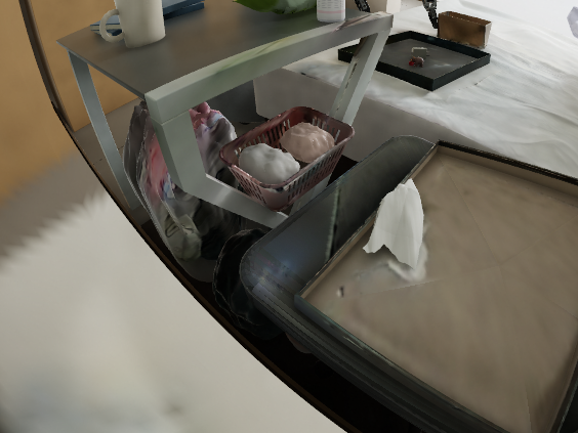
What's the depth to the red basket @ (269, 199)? 485mm.
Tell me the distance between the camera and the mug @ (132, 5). 407mm.
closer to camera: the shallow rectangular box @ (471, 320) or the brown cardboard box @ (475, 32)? The shallow rectangular box.
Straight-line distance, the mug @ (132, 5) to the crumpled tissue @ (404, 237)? 525mm.
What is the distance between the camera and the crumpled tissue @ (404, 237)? 430mm.
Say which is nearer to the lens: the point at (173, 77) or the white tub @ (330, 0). The point at (173, 77).
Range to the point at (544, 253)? 362mm.
